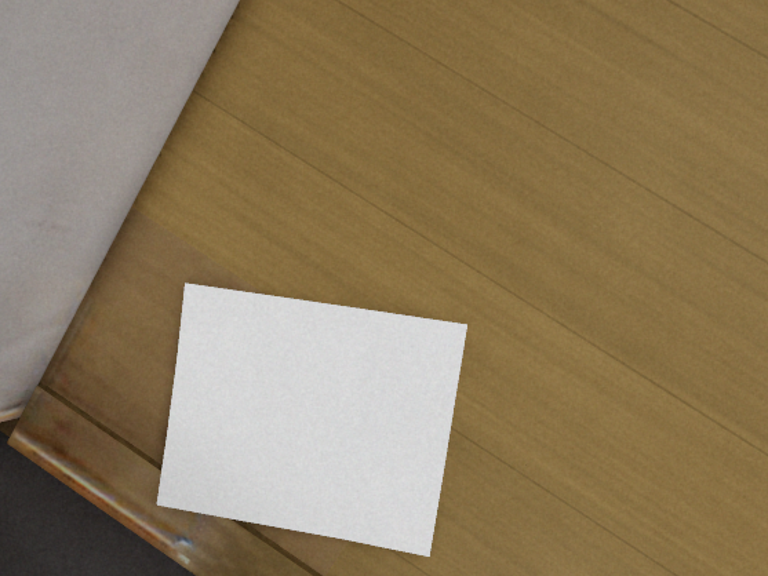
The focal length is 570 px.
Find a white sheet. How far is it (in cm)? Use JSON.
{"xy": [346, 396], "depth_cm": 27.8}
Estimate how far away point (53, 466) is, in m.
0.301
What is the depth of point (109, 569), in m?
0.266
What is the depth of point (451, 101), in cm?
25.9
